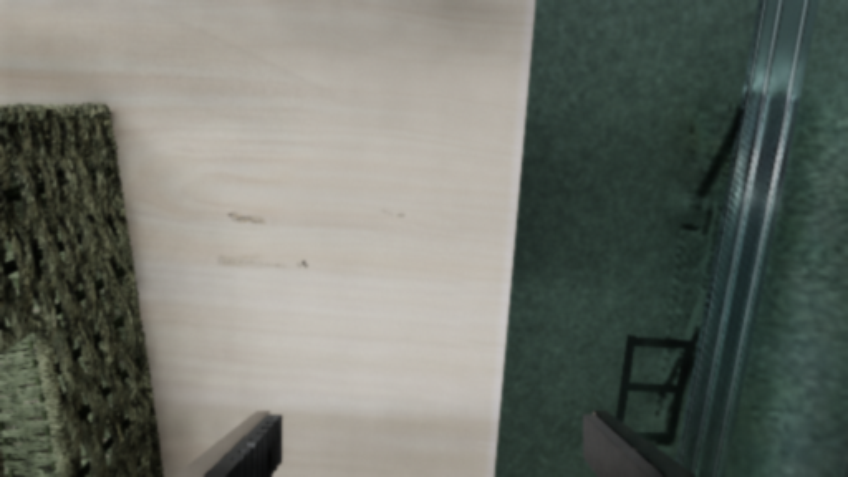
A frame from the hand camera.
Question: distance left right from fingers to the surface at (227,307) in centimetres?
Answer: 11.5 left

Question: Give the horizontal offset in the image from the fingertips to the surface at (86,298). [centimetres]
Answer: 16.5 left

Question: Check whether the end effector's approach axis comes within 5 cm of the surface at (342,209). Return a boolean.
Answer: false

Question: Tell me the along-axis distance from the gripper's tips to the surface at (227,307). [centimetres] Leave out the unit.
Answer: 17.4

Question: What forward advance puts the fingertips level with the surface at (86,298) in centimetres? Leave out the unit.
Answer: 12.3

